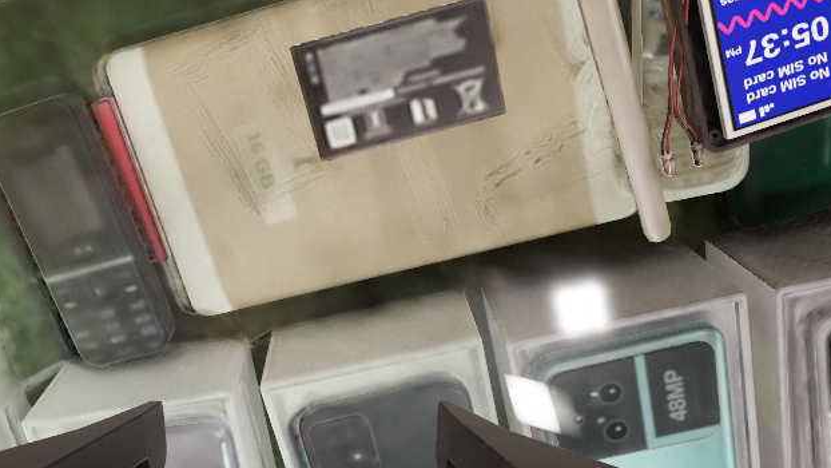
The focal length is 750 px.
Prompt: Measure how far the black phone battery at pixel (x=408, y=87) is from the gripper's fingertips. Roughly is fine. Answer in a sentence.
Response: Measured at the fingertips, my distance to the black phone battery at pixel (x=408, y=87) is 10 centimetres.

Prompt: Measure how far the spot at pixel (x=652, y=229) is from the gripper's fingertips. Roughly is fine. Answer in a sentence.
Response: Measured at the fingertips, my distance to the spot at pixel (x=652, y=229) is 12 centimetres.

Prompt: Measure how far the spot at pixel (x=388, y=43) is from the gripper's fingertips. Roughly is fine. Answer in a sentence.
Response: Measured at the fingertips, my distance to the spot at pixel (x=388, y=43) is 10 centimetres.

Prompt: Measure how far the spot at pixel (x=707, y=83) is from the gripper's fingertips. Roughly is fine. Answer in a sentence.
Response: Measured at the fingertips, my distance to the spot at pixel (x=707, y=83) is 14 centimetres.

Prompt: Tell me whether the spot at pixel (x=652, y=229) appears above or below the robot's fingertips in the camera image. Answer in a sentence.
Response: The spot at pixel (x=652, y=229) appears above the robot's fingertips in the camera image.

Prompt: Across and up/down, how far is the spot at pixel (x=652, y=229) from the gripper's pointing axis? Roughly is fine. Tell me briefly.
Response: Move 10 centimetres right and 3 centimetres up.

